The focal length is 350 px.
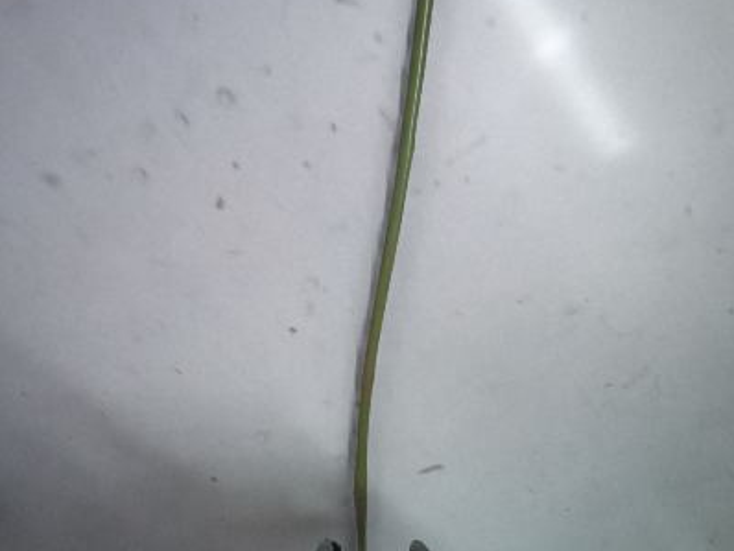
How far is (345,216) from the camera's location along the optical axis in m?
0.089

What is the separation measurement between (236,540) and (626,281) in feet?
0.505

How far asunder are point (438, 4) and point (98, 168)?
3.43 inches

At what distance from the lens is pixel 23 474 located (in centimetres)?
11.2

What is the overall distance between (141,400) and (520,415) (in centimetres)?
11.8

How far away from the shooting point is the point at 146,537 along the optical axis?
0.406ft

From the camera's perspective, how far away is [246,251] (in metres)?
0.091

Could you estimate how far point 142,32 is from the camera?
0.240ft

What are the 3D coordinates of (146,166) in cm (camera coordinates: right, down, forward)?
(-5.4, -2.7, 8.2)

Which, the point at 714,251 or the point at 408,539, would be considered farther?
the point at 408,539

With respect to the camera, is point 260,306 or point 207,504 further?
point 207,504

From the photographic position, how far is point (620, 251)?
3.78 inches

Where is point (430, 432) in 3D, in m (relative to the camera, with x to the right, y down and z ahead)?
(0.020, 0.050, 0.114)

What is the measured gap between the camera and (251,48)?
7.5cm

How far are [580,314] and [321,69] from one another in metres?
0.094

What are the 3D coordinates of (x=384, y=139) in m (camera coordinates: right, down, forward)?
(0.004, -0.033, 0.083)

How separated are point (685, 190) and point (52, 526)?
22.3 centimetres

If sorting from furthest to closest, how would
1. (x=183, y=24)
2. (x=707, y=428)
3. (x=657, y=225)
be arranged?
(x=707, y=428)
(x=657, y=225)
(x=183, y=24)

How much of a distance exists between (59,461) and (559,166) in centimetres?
17.4

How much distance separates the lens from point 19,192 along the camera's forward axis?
8.3cm

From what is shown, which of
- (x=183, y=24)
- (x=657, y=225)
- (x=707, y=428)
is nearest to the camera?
(x=183, y=24)

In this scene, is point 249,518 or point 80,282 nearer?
point 80,282

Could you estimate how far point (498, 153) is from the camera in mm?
86
